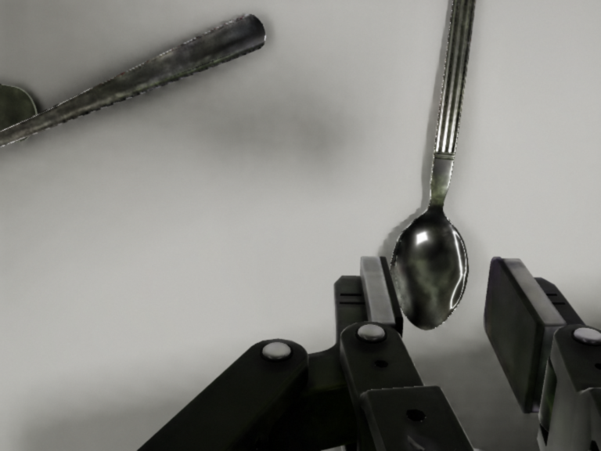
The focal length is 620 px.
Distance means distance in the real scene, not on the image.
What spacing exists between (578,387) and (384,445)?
1.57 inches

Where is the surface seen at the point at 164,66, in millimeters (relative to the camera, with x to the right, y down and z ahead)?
(-50, -58, 227)

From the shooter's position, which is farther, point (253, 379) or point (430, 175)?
point (430, 175)

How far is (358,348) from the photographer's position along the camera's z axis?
11.5 cm

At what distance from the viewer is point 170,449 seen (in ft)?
0.30

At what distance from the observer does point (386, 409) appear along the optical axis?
0.299 ft

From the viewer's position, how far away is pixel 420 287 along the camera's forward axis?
248mm

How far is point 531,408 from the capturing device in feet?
0.44

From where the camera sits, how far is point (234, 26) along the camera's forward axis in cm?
22.5

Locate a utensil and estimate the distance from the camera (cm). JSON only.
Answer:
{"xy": [252, 37], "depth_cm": 22.6}

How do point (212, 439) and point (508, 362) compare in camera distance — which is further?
point (508, 362)

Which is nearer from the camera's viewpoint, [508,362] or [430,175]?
[508,362]

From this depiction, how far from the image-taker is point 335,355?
0.404 feet

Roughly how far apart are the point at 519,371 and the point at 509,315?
0.01 m

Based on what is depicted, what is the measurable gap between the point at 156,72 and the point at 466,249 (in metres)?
0.14

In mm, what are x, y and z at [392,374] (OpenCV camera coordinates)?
(16, 26, 107)

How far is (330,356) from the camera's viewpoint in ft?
0.40

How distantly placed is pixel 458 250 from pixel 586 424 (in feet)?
0.50
